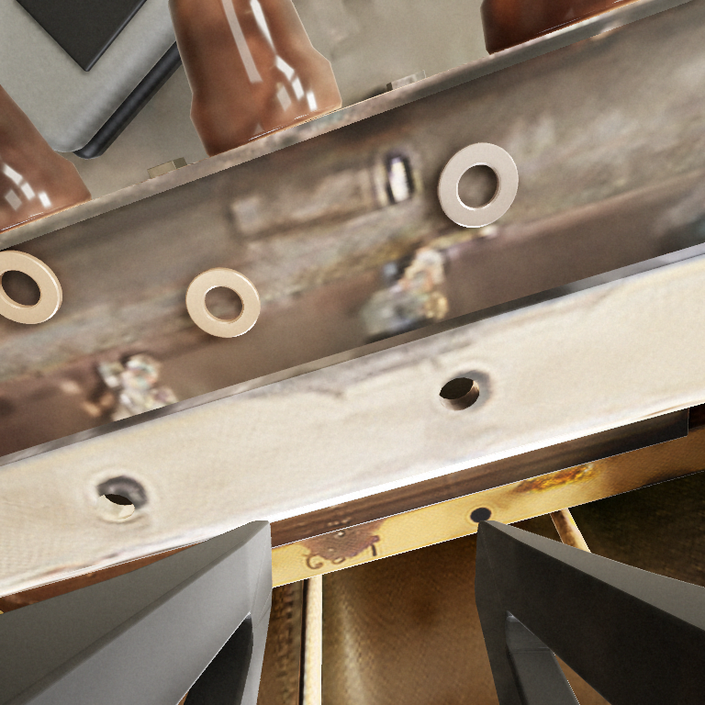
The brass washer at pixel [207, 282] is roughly 23 millimeters across.
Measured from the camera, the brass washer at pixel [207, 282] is 142 millimeters away.
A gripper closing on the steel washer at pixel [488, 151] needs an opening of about 23 millimeters.
